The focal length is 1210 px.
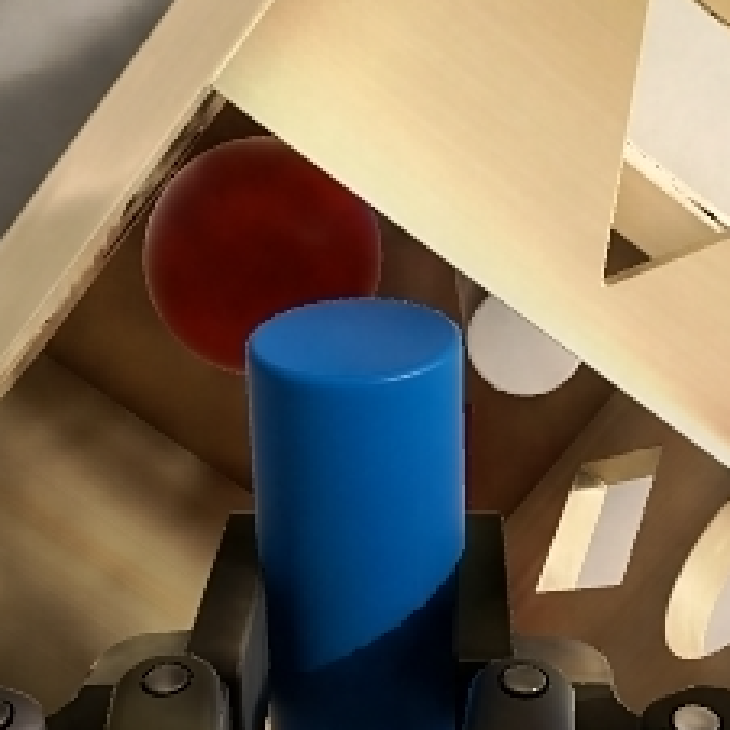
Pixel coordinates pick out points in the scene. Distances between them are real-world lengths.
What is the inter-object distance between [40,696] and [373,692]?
7.2 cm

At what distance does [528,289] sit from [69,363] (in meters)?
0.169

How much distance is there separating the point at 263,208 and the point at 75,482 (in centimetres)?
7.6

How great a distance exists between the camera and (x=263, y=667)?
0.562 feet

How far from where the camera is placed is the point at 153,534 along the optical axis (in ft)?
0.902

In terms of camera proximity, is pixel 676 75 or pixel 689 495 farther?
pixel 676 75

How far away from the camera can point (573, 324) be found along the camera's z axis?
0.171 m

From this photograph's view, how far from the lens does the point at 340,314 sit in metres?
0.171

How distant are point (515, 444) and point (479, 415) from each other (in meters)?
0.012

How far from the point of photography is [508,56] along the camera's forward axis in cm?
15.8

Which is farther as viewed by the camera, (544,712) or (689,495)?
(689,495)

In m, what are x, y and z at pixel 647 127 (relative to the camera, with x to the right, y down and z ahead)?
(0.070, -0.059, 0.291)

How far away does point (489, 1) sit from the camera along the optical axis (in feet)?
0.510

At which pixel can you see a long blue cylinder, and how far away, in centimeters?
(382, 544), 16.0 centimeters

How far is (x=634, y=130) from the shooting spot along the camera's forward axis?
0.955 feet

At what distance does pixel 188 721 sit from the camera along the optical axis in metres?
0.138

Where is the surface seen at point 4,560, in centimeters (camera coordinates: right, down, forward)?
(-6.6, 3.5, 23.5)
